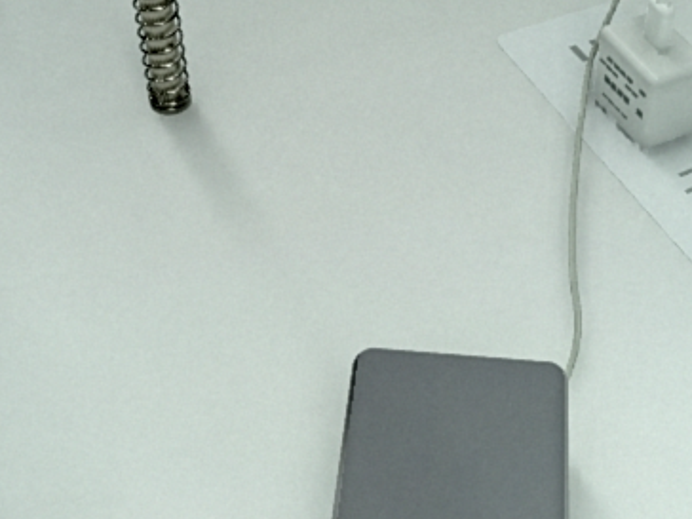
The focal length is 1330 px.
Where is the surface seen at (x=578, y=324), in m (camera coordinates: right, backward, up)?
(0.073, -0.415, -0.020)

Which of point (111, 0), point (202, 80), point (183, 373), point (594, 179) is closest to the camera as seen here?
point (183, 373)

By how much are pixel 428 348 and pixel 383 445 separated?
7.6cm

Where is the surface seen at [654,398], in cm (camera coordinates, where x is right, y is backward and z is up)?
(9.4, -39.9, -4.2)

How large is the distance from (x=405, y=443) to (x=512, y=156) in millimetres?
163

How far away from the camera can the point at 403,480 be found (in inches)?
13.27

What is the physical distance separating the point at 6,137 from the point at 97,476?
0.517ft

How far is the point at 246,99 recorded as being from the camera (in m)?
0.502

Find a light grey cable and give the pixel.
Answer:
(575, 288)

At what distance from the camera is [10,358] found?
1.370 feet

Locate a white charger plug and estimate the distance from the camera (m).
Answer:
(637, 88), 0.461 m

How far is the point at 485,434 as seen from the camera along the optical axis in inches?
13.63

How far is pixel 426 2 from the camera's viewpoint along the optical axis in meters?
0.542

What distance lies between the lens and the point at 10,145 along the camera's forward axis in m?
0.487

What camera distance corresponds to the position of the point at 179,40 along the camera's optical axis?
0.477m

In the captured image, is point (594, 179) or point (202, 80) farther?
point (202, 80)

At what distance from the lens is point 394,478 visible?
33.8 cm

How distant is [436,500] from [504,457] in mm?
22

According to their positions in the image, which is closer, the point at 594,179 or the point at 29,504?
the point at 29,504
